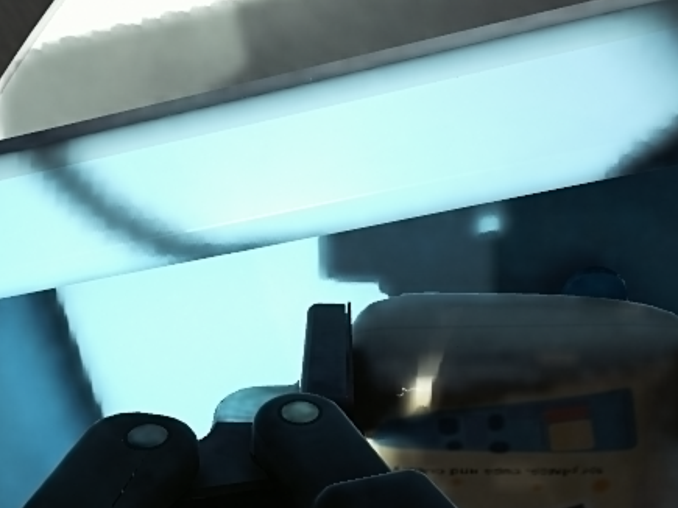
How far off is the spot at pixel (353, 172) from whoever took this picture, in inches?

5.3 inches

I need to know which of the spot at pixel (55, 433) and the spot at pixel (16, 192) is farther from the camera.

the spot at pixel (55, 433)

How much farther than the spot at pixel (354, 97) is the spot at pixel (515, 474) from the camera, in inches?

1.2 inches

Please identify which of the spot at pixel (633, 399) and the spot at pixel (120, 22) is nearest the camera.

the spot at pixel (633, 399)

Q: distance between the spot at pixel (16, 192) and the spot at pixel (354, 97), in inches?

2.1 inches

